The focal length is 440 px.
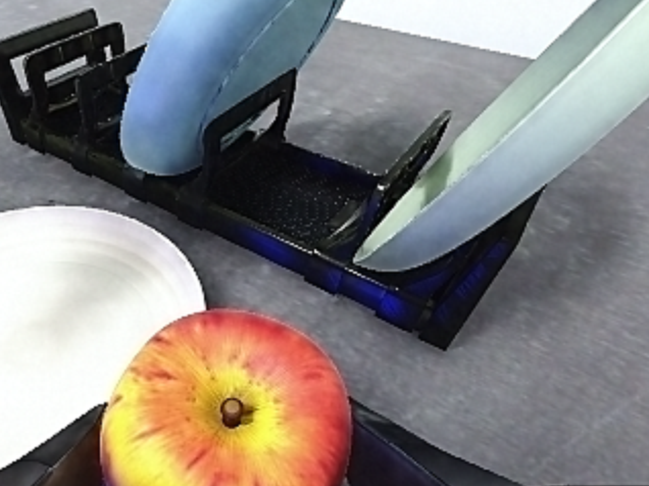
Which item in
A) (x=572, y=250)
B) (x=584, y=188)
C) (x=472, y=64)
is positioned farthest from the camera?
(x=472, y=64)

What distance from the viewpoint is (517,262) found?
34.3 cm

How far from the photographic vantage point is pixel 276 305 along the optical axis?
27.1cm

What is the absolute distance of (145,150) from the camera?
0.247 meters

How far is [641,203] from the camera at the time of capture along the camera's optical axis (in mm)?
423

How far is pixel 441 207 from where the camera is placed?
18.5 cm

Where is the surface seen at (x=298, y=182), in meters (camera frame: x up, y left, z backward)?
(0.042, 0.028, -0.359)

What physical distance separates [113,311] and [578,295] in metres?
0.288

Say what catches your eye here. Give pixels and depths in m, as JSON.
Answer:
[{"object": "black plate rack", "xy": [74, 111], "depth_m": 0.398}, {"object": "blue plate", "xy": [176, 90], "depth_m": 0.219}]

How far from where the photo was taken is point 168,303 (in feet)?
0.803

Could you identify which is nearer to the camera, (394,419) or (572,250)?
(394,419)

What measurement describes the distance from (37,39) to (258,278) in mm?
288

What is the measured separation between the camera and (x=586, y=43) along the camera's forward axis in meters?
0.318

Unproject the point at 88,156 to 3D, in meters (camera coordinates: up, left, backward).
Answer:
(0.069, 0.191, -0.329)

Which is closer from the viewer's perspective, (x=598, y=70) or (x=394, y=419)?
(x=598, y=70)

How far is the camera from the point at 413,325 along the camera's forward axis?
0.270 metres

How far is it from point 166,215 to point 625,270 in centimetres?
30.9

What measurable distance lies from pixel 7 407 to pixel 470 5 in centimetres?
65.5
